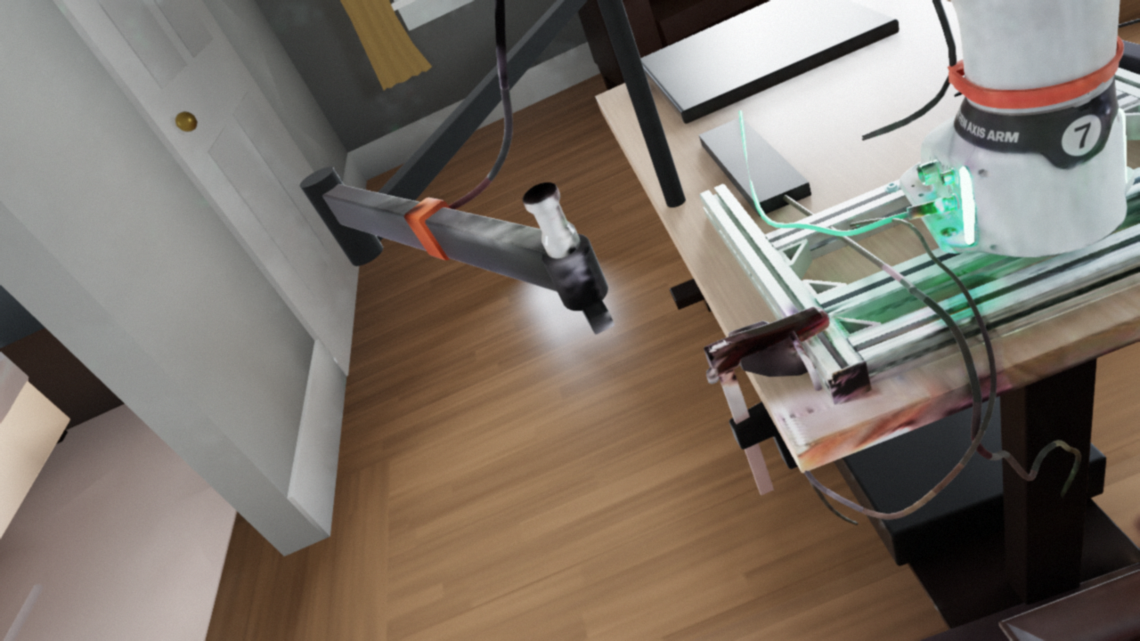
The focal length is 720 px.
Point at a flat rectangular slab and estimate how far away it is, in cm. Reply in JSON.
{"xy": [780, 28], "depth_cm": 140.4}
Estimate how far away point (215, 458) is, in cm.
168.1
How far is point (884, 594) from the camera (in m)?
1.257
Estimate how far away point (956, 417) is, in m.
1.242
